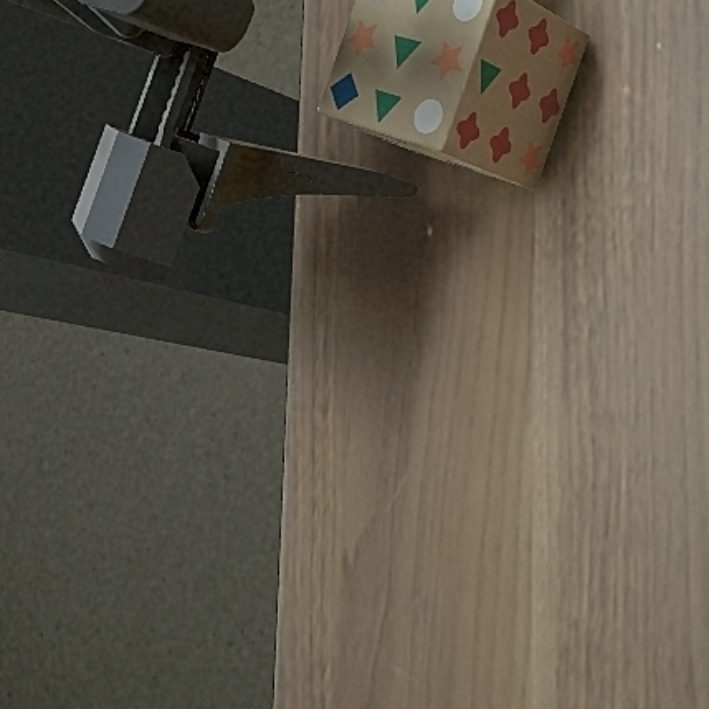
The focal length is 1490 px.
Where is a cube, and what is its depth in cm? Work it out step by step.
Pixel: (519, 61)
Opposite edges: (346, 28), (564, 104)
Size in pixels = sqrt((564 - 346)^2 + (104 - 28)^2) = 231 px
Physical size ≈ 7.8 cm
Distance = focal length * physical size / size in pixels = 1490 * 7.8 / 231 = 50.3 cm
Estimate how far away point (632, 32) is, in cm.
50.1
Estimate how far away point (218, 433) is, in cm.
175.4
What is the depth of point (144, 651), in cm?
175.0
